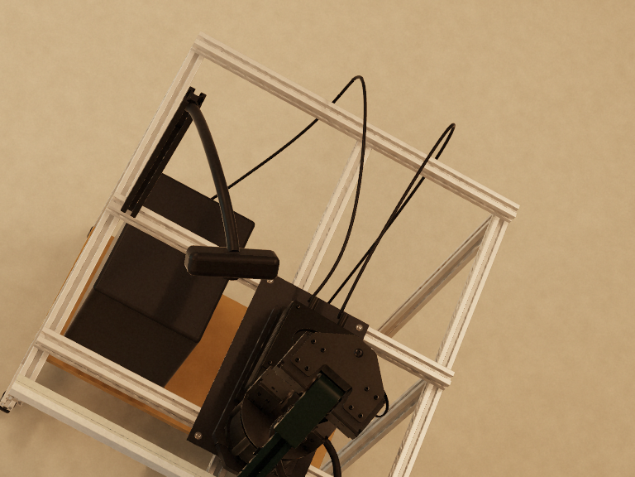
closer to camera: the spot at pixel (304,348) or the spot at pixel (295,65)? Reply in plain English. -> From the camera's viewpoint, the closer of the spot at pixel (304,348) and the spot at pixel (295,65) is the spot at pixel (304,348).
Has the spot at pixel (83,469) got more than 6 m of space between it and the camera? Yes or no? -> No.
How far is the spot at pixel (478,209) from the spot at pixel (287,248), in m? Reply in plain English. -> The 3D distance between the spot at pixel (478,209) and the spot at pixel (287,248) comes to 0.36 m.
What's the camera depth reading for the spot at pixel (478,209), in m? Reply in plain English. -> The camera depth at the spot at pixel (478,209) is 3.16 m.
